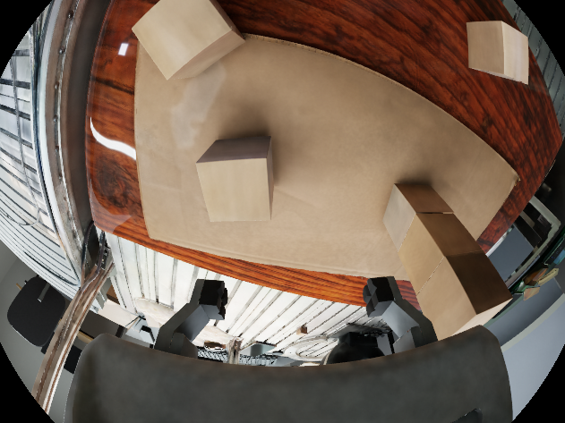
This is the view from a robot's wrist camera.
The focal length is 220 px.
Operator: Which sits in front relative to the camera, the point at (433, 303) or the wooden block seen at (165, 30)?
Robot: The wooden block seen at (165, 30) is in front.
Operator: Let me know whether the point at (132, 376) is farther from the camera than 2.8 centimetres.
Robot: Yes
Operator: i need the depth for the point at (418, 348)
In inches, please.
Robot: Roughly 2.5 inches.
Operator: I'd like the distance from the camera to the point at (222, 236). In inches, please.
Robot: 11.4 inches, roughly.
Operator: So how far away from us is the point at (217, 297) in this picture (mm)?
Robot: Roughly 96 millimetres from the viewpoint.
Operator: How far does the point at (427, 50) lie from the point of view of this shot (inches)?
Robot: Roughly 5.7 inches from the viewpoint.
